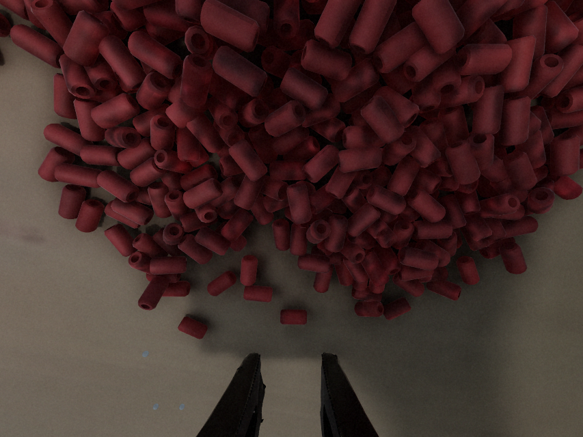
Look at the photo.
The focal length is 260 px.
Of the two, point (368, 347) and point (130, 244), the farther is point (368, 347).
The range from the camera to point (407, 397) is 5.0 in.
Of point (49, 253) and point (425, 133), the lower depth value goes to point (425, 133).
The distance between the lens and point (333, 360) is 3.3 in.
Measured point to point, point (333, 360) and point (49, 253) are 4.2 in apart.
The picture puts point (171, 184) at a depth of 3.1 in.
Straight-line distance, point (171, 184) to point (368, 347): 4.1 in.
